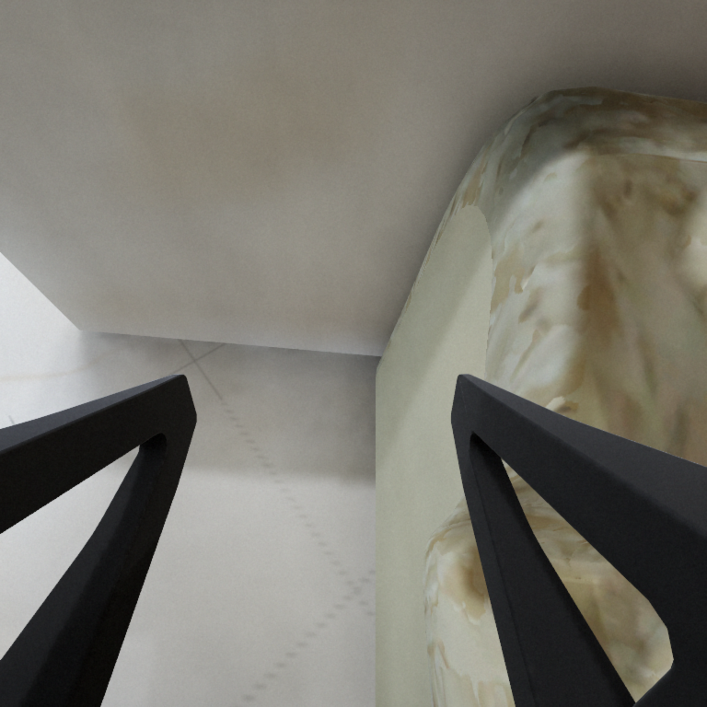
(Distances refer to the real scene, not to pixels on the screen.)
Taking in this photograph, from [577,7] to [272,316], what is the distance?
0.742 m

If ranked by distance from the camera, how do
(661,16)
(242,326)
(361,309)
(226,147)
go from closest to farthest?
(661,16) → (226,147) → (361,309) → (242,326)

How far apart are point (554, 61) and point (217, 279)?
0.670 m

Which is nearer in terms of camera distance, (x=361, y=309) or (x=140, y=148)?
(x=140, y=148)

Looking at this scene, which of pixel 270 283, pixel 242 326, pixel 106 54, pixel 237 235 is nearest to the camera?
pixel 106 54

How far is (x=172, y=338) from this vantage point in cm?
103.5

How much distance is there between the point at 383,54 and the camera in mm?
427

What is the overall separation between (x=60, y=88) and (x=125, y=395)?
2.053 ft

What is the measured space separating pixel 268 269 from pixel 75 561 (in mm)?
741

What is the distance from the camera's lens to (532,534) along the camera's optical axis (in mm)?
68

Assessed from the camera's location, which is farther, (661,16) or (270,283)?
(270,283)

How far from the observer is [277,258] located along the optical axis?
73.4 centimetres

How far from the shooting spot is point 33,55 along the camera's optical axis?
439mm

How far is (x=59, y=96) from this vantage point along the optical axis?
478mm

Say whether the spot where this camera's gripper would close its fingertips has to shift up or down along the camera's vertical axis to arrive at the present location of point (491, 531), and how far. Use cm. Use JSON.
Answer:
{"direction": "down", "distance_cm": 2.3}

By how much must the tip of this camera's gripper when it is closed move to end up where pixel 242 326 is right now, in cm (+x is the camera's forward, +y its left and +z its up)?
(87.6, 28.4, 8.2)

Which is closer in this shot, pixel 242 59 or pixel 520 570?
pixel 520 570

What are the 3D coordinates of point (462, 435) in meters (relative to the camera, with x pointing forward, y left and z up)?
(0.084, -0.025, -0.019)

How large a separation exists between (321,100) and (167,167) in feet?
0.864

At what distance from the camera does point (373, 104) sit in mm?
475

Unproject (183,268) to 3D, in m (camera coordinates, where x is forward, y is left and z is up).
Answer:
(0.770, 0.355, 0.178)

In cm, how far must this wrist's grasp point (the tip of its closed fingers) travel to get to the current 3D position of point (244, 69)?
51.5

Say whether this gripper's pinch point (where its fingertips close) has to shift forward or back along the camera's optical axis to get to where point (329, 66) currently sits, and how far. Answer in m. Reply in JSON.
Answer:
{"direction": "forward", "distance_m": 0.349}

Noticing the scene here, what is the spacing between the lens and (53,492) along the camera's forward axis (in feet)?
0.166

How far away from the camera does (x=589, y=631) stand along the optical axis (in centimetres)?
6.0

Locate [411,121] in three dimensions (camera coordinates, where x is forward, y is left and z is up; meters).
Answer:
(0.493, -0.078, 0.310)

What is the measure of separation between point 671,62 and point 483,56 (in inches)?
8.53
